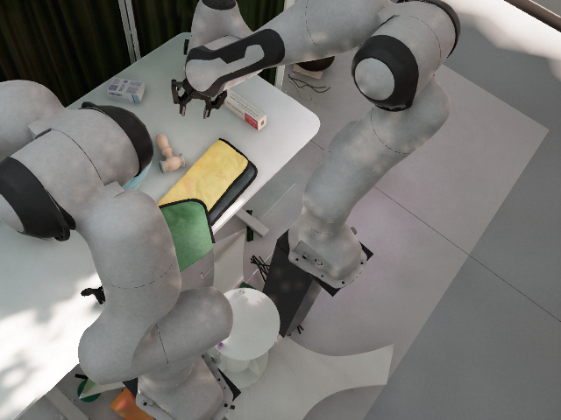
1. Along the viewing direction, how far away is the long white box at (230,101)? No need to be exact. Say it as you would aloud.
one hundred forty-eight centimetres
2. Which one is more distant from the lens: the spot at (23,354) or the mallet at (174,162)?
the mallet at (174,162)
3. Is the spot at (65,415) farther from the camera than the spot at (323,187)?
yes
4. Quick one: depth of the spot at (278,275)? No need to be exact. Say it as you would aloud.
one hundred forty-eight centimetres
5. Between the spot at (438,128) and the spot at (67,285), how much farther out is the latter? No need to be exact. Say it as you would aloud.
thirty-seven centimetres
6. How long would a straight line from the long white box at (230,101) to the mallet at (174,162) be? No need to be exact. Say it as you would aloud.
twenty-seven centimetres
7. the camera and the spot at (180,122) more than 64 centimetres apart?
yes
